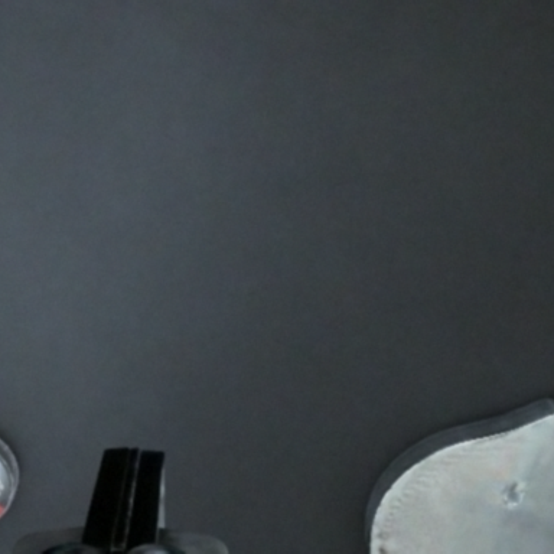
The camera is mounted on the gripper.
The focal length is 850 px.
Find the distance between the spot at pixel (455, 508) and the camera. Give it in cm. No need to be exact. Say it as you would aloud.
=> fifty-three centimetres
Find the distance between the spot at pixel (134, 303) and the camera. Give it in cm. No need to be exact. Say it as you would aloud.
=> fifty centimetres
Whether the spot at pixel (455, 508) is to the gripper's right. True or false?
=> true
quick one: wrist camera frame, up or down for the fingers to point at the spot at pixel (455, 508)
=> down
